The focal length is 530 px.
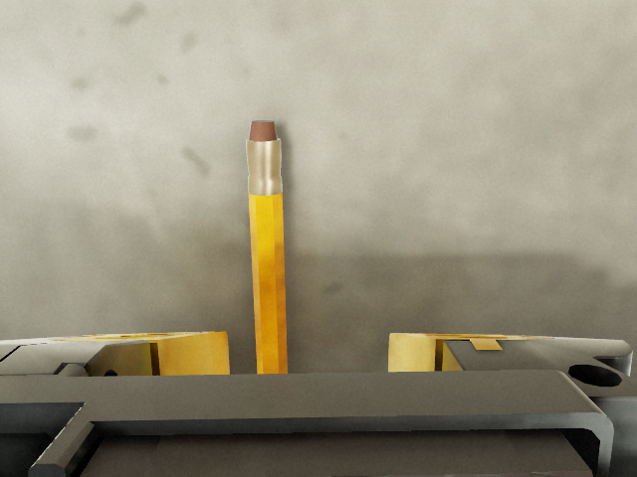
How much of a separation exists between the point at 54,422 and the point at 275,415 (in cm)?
2.1

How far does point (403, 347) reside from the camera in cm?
10.7

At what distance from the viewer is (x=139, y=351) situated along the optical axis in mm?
71

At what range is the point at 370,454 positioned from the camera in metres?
0.043

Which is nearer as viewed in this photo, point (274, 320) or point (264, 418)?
point (264, 418)

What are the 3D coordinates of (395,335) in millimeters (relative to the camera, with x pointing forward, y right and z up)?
(122, 18, -22)

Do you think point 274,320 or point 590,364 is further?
point 274,320

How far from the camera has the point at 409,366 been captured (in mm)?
97

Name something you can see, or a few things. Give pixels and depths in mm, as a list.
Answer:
- yellow pencil [270, 296]: 126 mm

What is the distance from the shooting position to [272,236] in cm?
12.1

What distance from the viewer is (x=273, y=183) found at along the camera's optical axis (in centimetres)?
11.7

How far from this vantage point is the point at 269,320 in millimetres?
127

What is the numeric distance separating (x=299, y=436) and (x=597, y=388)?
37 mm

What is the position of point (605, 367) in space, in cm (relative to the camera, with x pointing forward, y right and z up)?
(6.5, 3.6, -1.6)

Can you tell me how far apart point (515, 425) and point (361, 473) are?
1.5 cm

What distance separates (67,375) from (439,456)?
3.8 cm

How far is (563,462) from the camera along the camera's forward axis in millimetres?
42
